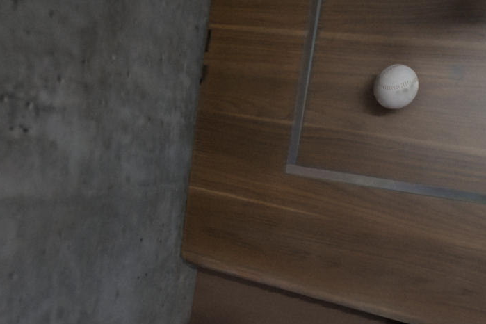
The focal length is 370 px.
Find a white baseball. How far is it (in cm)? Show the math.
Location: (393, 77)
Opposite edges: (381, 71), (410, 101)
Size in the image = sqrt((410 - 381)^2 + (101 - 71)^2) = 42 px
Actual size ≈ 7.2 cm
Depth = focal length * actual size / size in the image = 370 * 7.2 / 42 = 63.4 cm
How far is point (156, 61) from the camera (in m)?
0.64
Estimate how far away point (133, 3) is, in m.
0.56
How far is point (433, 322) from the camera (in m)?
0.70
